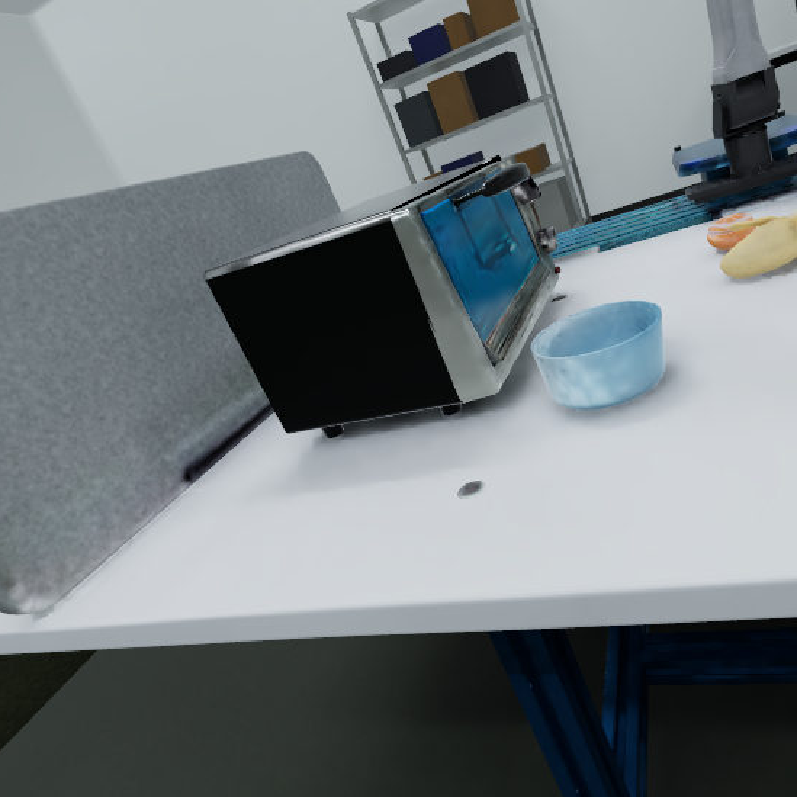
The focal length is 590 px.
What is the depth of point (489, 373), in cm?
52.9
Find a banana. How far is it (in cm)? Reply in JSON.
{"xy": [791, 228], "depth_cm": 60.4}
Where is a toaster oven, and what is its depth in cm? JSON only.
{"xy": [420, 308], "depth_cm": 50.9}
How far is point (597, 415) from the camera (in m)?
0.477
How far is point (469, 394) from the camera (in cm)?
53.5
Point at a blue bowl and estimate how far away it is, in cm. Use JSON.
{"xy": [626, 362], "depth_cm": 45.7}
